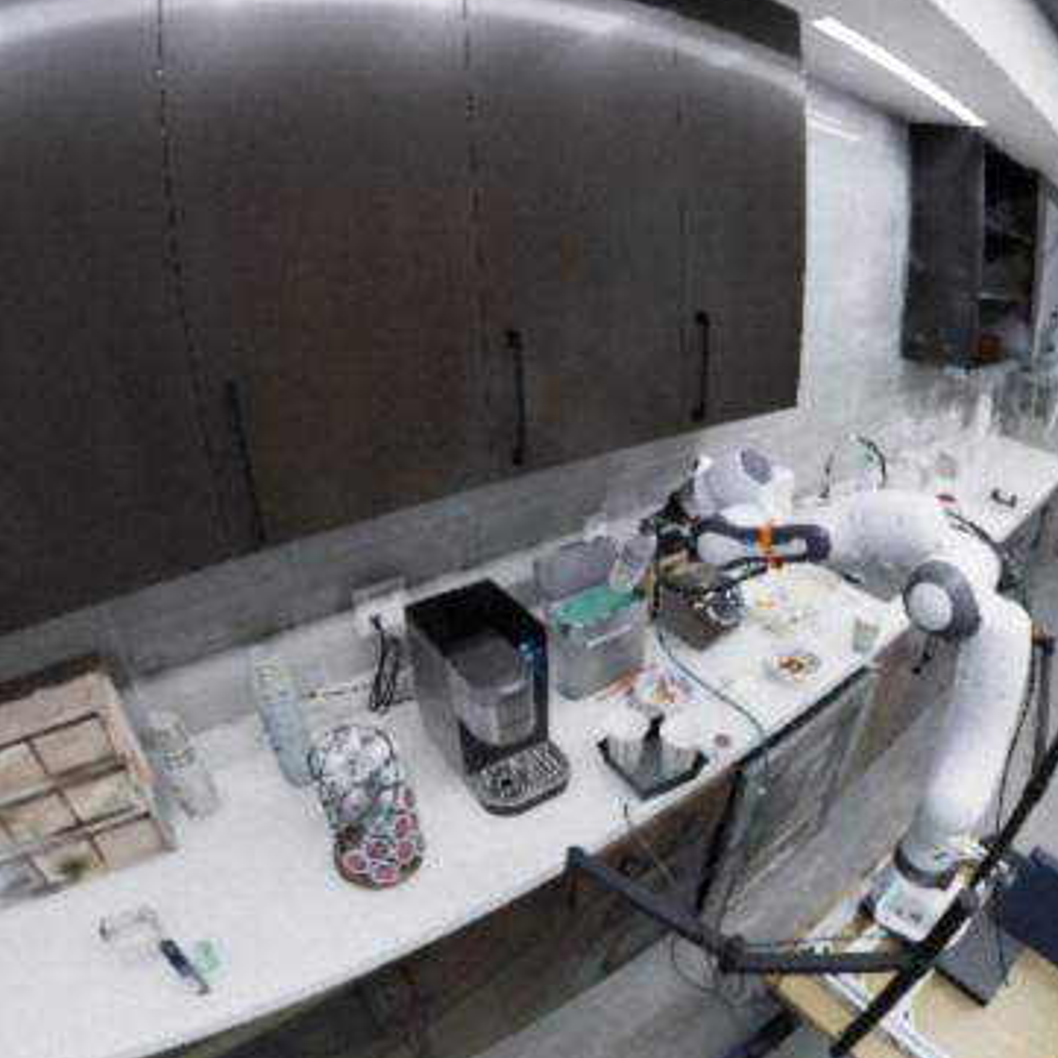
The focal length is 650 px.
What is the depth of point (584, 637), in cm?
142.7
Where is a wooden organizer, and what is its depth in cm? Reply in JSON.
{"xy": [54, 754], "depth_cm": 91.9}
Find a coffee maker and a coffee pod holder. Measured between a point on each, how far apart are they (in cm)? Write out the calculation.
Coffee maker: at (502, 681), depth ≈ 106.7 cm
Coffee pod holder: at (364, 851), depth ≈ 99.9 cm
Gap across the image ≈ 36.8 cm
Depth gap = 106.7 − 99.9 = 6.8 cm
Total distance = √(gap across the image² + depth gap²) = √(36.8² + 6.8²) = 37.4 cm
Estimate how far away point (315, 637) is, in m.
1.364
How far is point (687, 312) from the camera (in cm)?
116.6
